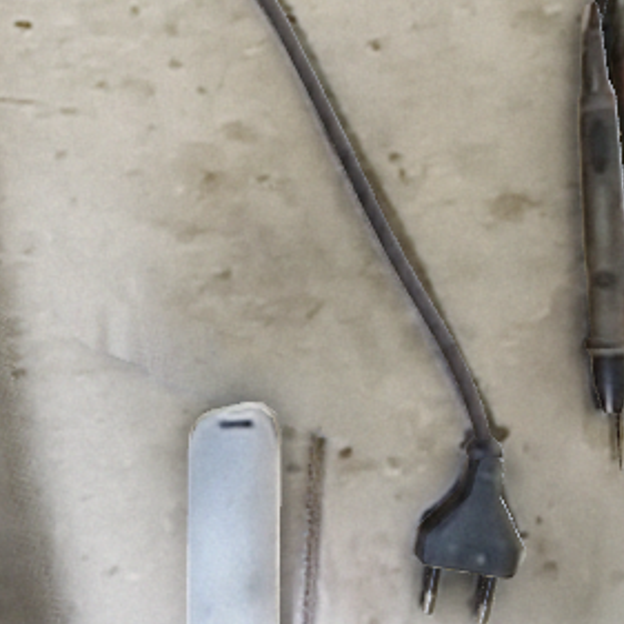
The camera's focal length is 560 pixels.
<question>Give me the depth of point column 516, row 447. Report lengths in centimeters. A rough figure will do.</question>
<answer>21 centimeters</answer>
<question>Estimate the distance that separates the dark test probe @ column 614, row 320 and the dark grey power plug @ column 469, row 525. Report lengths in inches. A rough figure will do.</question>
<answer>3 inches</answer>
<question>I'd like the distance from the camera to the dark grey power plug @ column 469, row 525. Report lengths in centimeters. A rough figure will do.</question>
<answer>19 centimeters</answer>
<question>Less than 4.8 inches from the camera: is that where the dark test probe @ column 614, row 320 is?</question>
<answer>nope</answer>
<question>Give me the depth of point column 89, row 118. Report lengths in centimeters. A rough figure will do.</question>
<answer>19 centimeters</answer>
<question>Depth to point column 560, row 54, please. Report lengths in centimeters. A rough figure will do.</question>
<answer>22 centimeters</answer>
